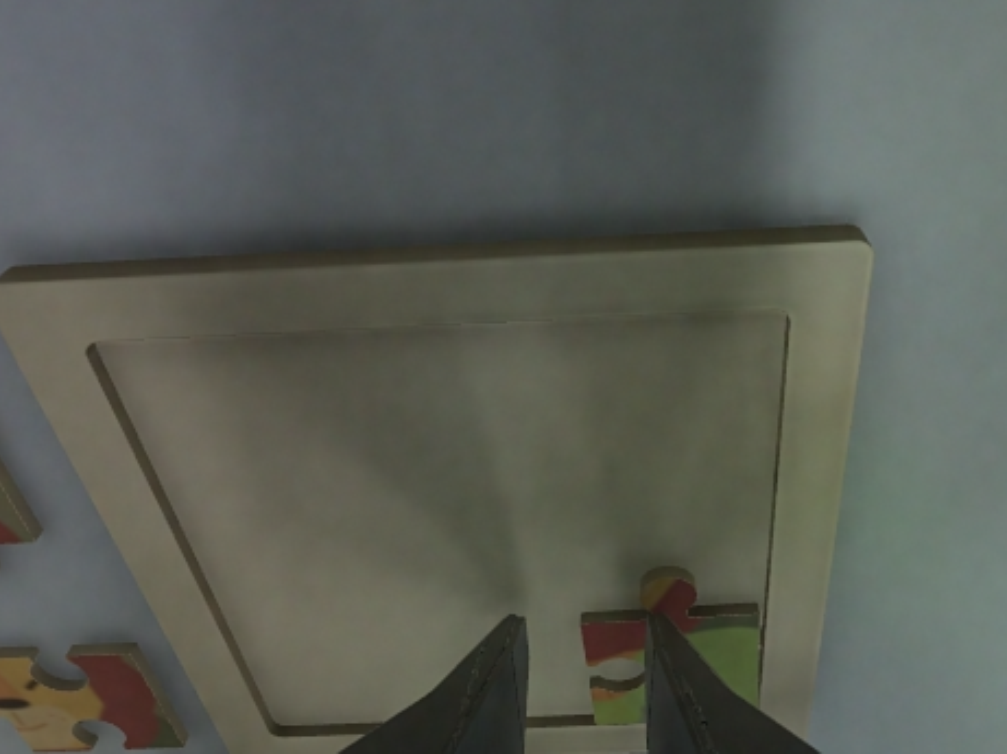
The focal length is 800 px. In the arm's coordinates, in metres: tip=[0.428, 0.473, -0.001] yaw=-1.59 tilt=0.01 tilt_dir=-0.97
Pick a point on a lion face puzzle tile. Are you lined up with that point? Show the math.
Lion face puzzle tile: pixel (116, 698)
Where the gripper would land: (584, 567)
Error right in the picture ≈ -0.086 m
Error up in the picture ≈ -0.035 m
Picture right, in the arm's axes = (cos(yaw), sin(yaw)) = (cos(-1.59), sin(-1.59)) = (-0.019, -1.000)
Picture up, in the arm's axes = (-sin(yaw), cos(yaw)) = (1.000, -0.019)
Move = error right × picture right + error up × picture up = -0.086 × (-0.019, -1.000) + (-0.035) × (1.000, -0.019) = (-0.033, 0.087) m
Target = tip + move = (0.428, 0.473) + (-0.033, 0.087) = (0.395, 0.560) m
Distance to move = √((-0.033)² + 0.087²) = 0.093 m
Lined up (within 0.02 m)? 0.093 ≥ 0.02, so no
